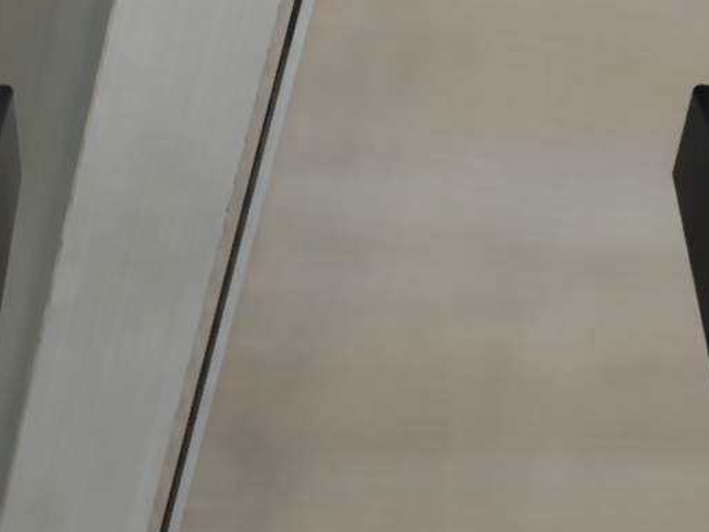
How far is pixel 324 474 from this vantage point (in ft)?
0.61

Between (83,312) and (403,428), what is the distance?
2.01 inches

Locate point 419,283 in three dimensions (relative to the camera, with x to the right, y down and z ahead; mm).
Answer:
(8, 2, 183)

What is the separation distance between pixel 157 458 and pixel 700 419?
0.09 meters

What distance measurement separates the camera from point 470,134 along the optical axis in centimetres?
17.8

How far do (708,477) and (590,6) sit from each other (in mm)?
79

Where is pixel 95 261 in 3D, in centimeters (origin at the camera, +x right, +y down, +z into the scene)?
(-2.7, 0.0, 15.5)

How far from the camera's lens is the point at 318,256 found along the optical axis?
0.17 m

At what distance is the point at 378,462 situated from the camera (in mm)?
191

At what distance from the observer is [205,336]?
16.9 cm

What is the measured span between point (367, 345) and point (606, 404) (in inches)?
1.63

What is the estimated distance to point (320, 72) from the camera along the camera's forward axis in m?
0.17

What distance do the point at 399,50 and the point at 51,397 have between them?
0.06 m

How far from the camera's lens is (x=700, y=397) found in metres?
0.21

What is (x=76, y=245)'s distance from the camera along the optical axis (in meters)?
0.15

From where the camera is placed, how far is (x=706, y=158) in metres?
0.12

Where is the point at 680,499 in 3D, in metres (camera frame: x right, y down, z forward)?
(0.047, 0.034, 0.221)
